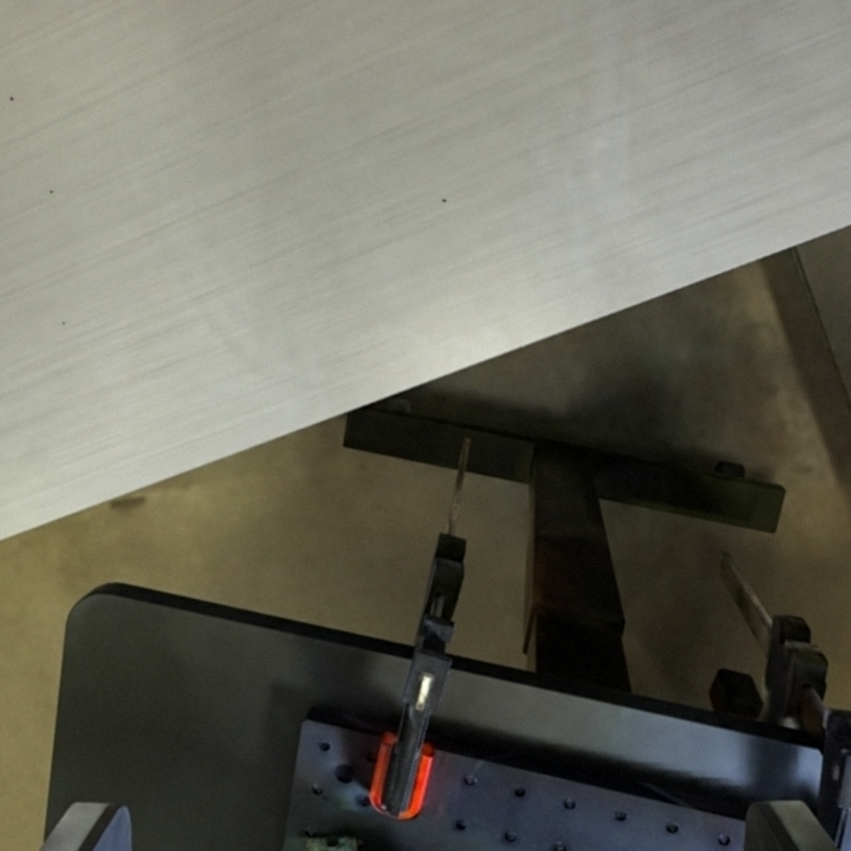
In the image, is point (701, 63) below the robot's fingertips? no
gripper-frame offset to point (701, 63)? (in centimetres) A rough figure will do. right 12cm, up 18cm, forward 24cm
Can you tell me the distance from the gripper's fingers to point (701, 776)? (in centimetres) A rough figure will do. 36cm
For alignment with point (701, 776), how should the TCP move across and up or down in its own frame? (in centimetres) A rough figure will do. right 14cm, down 16cm
